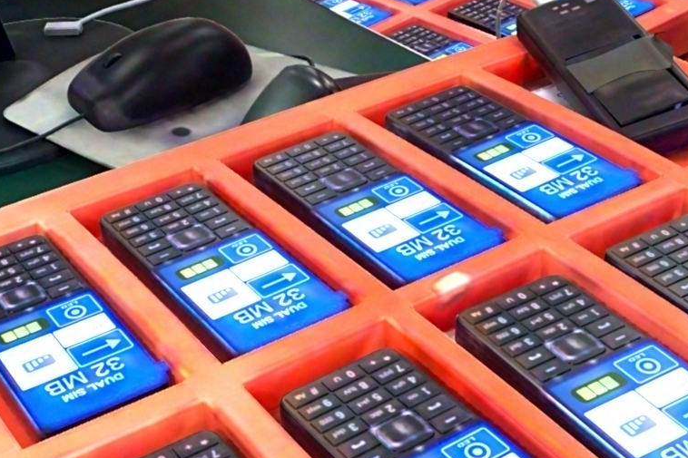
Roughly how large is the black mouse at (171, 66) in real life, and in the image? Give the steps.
Physical size ~ 10.9 cm
Opposite edges: (69, 105), (241, 40)
Size in the image = sqrt((241 - 69)**2 + (105 - 40)**2) = 184 px
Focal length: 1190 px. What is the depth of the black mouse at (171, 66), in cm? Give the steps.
Depth = focal length * physical size / size in the image = 1190 * 10.9 / 184 = 70.5 cm
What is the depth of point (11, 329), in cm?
42.0
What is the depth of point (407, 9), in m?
0.925
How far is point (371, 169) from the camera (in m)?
0.491
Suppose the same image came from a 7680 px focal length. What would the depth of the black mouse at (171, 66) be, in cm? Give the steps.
Depth = focal length * physical size / size in the image = 7680 * 10.9 / 184 = 455.0 cm
